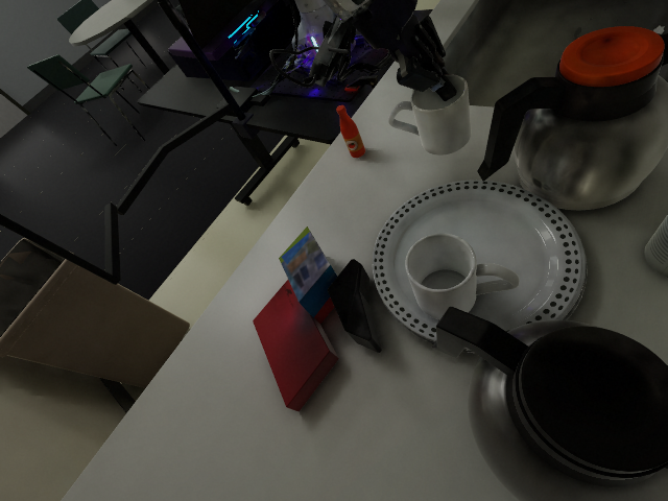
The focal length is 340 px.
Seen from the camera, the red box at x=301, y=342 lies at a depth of 18.5 inches.
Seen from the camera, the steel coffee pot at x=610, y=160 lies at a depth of 15.2 inches.
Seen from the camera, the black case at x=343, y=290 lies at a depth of 18.6 inches.
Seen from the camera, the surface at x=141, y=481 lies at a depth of 19.1 inches.
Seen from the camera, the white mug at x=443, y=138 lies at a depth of 19.5 inches.
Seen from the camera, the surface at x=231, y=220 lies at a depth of 81.6 inches.
